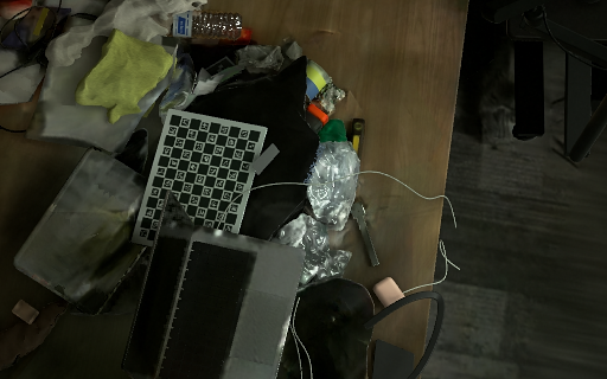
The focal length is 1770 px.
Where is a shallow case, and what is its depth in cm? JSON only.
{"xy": [80, 217], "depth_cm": 349.1}
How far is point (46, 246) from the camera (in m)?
3.470
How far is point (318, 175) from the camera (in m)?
3.532
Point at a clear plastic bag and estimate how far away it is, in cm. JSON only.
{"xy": [320, 199], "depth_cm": 352.7}
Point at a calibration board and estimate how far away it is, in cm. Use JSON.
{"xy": [190, 165], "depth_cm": 349.8}
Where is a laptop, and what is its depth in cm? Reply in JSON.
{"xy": [232, 297], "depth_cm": 342.4}
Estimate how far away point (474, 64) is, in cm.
446.7
